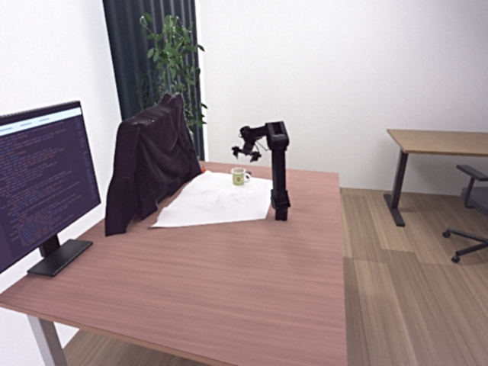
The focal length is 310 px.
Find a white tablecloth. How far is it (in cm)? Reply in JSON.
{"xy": [205, 189], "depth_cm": 175.8}
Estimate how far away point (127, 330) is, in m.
0.897
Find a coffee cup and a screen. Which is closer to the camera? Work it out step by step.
Coffee cup: at (235, 173), depth: about 180.7 cm
Screen: at (36, 172), depth: about 108.1 cm
Compare the depths: 108.1 < 180.7
Closer: screen
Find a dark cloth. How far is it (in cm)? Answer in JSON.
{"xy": [163, 167], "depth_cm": 165.9}
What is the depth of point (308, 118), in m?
3.441
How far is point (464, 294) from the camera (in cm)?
203.8
